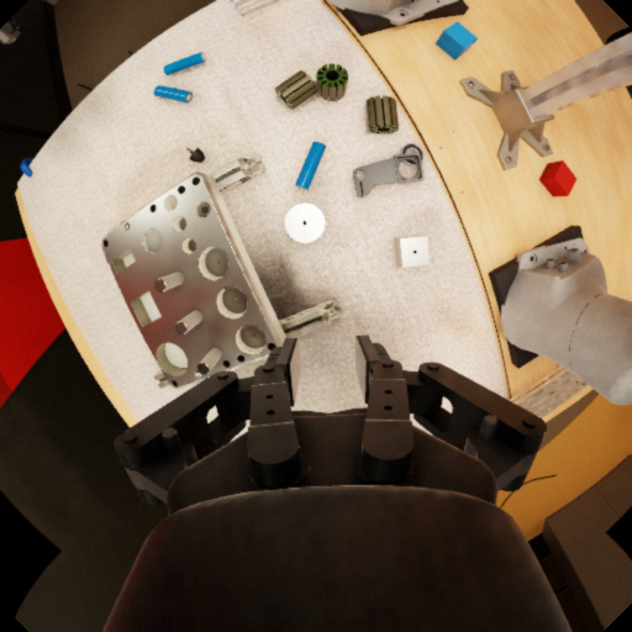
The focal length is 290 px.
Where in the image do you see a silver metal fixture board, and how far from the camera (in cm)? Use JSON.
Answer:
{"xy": [187, 264], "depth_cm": 32.6}

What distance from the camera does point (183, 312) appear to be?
1.127 feet

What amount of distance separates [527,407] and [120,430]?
1.095 meters

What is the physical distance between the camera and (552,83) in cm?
18.0

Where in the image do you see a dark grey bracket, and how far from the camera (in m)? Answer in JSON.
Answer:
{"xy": [389, 169], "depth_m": 0.330}

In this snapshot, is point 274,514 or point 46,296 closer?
point 274,514

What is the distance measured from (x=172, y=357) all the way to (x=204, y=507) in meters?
0.411

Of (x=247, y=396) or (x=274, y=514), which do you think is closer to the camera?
(x=274, y=514)

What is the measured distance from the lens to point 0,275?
1.606 feet

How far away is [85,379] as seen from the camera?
711 mm

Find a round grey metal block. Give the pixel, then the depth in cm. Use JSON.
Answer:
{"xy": [307, 217], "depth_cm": 33.9}

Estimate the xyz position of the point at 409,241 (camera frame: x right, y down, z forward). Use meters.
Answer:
(0.114, -0.092, 0.341)

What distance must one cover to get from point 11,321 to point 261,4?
3.065 ft

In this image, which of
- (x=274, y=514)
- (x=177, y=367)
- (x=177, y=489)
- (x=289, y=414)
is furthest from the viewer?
(x=177, y=367)

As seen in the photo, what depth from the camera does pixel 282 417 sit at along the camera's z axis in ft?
0.255

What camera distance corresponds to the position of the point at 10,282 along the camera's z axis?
1.718ft

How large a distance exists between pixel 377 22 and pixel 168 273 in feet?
1.486

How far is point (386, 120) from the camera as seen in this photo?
0.956 feet

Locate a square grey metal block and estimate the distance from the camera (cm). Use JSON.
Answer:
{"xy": [414, 247], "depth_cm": 34.3}

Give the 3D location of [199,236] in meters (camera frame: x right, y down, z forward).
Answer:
(-0.136, -0.093, 0.315)

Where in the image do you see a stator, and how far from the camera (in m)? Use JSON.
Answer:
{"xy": [335, 78], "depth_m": 0.291}

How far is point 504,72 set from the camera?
27.8 centimetres
